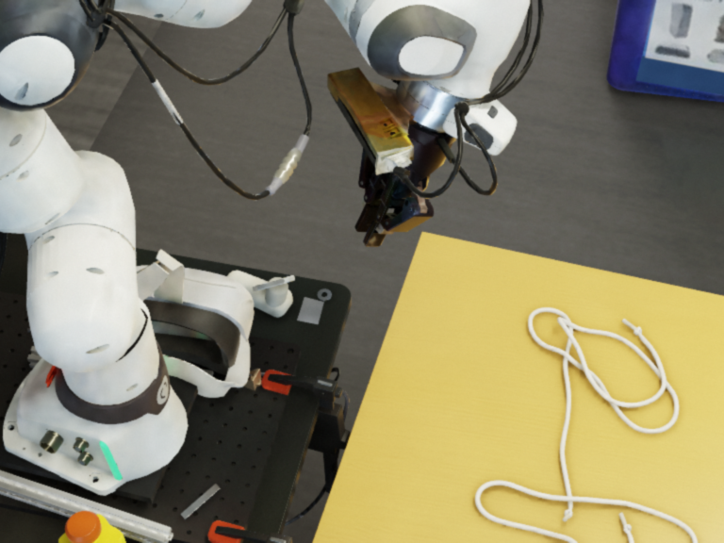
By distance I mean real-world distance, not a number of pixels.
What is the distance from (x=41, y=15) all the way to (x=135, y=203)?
7.415ft

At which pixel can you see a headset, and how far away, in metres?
(184, 330), 1.811 metres

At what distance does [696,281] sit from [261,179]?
40.69 inches

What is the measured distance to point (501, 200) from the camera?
132.86 inches

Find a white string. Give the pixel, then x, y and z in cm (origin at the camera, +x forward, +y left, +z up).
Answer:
[587, 499], at (174.9, -27.3, -27.6)

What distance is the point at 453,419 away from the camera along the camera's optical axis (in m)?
1.84

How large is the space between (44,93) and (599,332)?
961 millimetres

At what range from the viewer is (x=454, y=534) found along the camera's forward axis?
173.9 cm

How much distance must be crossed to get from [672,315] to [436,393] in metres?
0.34

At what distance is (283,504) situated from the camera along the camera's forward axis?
1.73 m

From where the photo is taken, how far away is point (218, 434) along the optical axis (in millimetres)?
1778

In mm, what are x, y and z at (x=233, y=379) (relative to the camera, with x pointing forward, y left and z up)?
(1758, 158, -132)

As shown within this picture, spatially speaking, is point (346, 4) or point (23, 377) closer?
point (346, 4)

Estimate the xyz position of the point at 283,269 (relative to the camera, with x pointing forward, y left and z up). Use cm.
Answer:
(325.9, 17.9, 0.5)

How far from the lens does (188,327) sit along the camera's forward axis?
174.1 centimetres

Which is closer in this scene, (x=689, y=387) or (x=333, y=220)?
(x=689, y=387)

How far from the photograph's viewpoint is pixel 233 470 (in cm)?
174.5

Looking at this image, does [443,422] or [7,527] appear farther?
[443,422]

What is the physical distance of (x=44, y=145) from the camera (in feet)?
4.30
